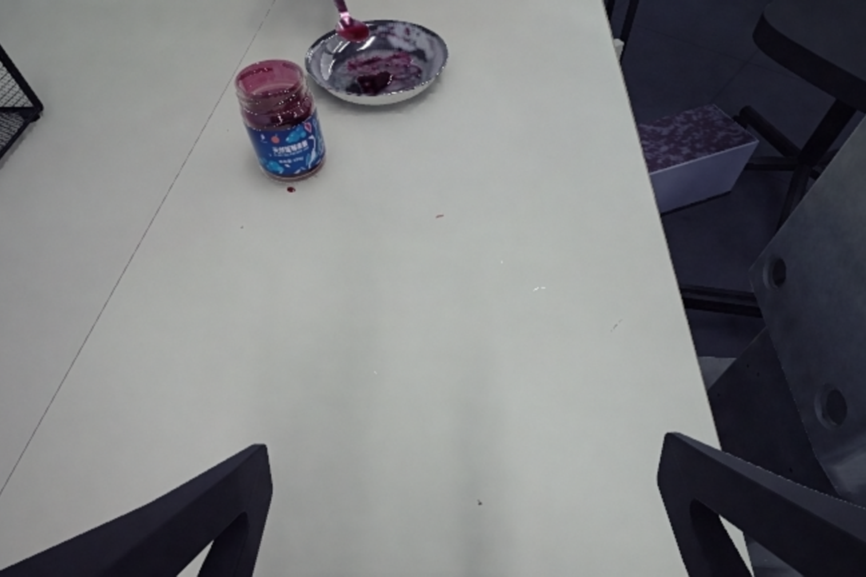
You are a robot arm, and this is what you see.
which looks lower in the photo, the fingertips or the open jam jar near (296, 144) The fingertips
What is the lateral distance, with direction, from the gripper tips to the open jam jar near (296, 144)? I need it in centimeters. 11.8 cm to the left
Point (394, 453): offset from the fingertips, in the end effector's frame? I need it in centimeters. 3.1 cm to the left, 11.5 cm down, 14.5 cm forward
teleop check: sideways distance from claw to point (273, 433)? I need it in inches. 4.1 in to the left
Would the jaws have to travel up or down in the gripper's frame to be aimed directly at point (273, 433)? Down
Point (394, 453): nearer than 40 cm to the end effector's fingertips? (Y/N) Y
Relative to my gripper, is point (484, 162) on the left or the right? Right
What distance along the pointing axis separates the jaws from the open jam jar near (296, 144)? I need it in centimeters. Roughly 32.0 cm
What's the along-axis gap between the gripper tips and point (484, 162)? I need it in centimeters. Roughly 36.1 cm
